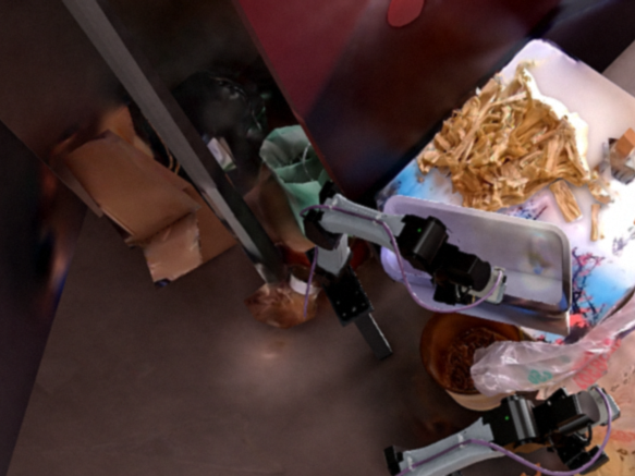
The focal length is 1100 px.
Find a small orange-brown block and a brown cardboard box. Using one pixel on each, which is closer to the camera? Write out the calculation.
Small orange-brown block: at (629, 142), depth ≈ 242.3 cm
Brown cardboard box: at (142, 183), depth ≈ 284.7 cm
Comparison: 242.3 < 284.7
Answer: small orange-brown block
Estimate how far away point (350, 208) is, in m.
2.020
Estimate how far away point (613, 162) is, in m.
2.480
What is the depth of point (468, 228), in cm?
225.1
